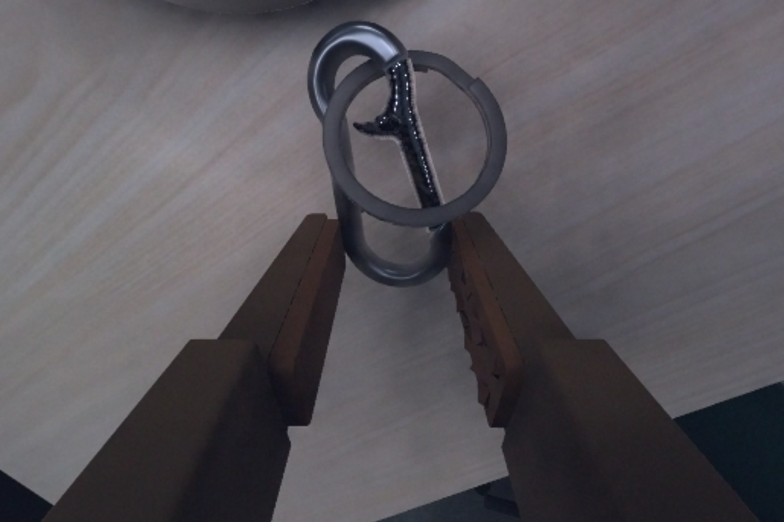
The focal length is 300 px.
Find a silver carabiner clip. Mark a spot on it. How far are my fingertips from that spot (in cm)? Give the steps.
Where the fingertips would meet: at (394, 242), depth ≈ 6.5 cm
Silver carabiner clip: at (401, 105), depth ≈ 4.8 cm
Ahead = object depth − fingertip depth = 4.8 − 6.5 = -1.7 cm
Right of the fingertips ≈ 0.1 cm
Down from the fingertips ≈ -2.3 cm
Total distance = √(ahead² + right² + down²) = √((-1.7)² + 0.1² + (-2.3)²) = 2.9 cm
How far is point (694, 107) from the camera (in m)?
0.09
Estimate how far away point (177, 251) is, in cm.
11.3
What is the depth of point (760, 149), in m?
0.09
